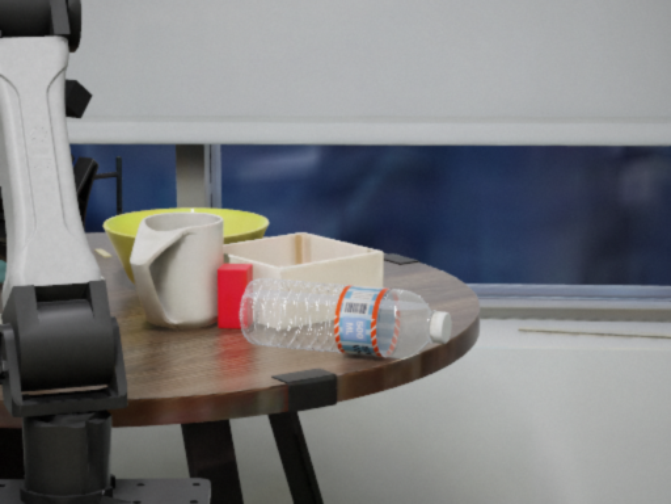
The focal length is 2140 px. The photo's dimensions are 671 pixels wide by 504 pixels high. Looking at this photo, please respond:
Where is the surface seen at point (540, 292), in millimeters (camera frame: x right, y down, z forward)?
(292, 57, 3042)

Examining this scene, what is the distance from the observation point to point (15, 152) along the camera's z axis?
153.2 cm

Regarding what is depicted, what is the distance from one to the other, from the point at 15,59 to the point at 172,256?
20.82 inches

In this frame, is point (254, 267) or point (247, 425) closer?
point (254, 267)

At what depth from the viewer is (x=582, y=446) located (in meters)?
2.826

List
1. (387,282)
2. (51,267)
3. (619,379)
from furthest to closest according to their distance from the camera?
(619,379)
(387,282)
(51,267)

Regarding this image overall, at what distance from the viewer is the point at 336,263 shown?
82.83 inches

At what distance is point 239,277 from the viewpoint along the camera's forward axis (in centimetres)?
206.9

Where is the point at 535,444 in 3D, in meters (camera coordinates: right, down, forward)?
(0.265, 0.254, 2.831)

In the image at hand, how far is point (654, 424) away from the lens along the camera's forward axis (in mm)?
2810

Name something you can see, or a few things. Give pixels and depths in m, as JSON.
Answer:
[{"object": "plastic water bottle", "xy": [328, 330], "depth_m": 1.956}, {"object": "black stand", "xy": [104, 176], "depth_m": 2.420}, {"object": "white mug", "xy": [185, 260], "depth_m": 2.060}]

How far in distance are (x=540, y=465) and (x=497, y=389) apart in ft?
0.389

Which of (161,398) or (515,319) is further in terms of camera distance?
(515,319)

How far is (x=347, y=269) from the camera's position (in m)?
2.115

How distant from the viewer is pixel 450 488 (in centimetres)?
285.4

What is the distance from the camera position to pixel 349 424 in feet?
9.350

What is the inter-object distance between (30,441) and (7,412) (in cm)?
35.0

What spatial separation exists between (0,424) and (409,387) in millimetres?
1071
